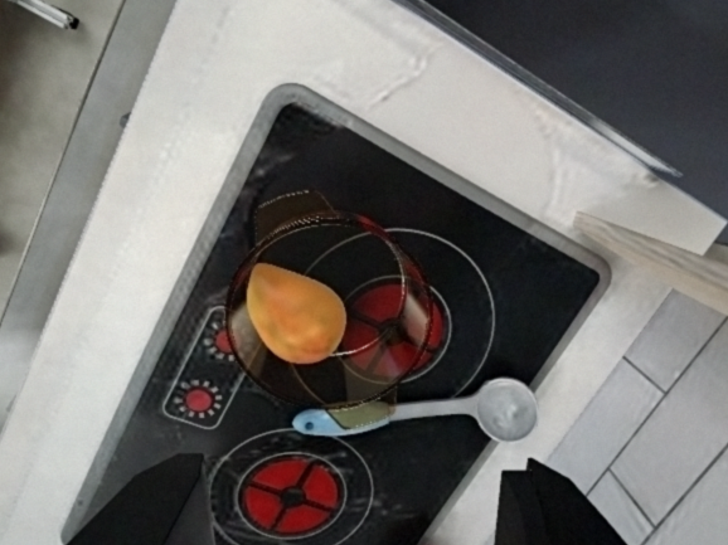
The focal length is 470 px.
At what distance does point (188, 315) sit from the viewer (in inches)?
8.91

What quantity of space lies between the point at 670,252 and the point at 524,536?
14.2cm

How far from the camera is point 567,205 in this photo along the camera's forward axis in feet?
0.75

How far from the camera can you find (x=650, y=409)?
23.3cm

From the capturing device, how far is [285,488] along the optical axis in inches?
10.42

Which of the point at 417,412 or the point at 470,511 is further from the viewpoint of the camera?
the point at 470,511

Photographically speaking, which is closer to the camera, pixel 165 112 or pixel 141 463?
pixel 165 112

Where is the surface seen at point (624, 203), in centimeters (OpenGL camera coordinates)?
(13.2, 3.5, -23.2)

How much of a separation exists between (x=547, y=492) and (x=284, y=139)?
0.17 m

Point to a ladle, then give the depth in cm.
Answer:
[514,421], 25.4 cm

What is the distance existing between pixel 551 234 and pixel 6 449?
29.5cm

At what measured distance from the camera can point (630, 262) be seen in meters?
0.24

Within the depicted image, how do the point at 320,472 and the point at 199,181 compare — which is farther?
the point at 320,472

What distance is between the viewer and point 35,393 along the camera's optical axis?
237 mm

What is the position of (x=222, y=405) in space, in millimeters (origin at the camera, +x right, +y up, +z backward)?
(-72, -68, -244)

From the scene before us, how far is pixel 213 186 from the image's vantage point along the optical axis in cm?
21.2

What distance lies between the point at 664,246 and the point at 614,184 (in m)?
0.07

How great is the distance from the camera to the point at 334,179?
0.21 metres
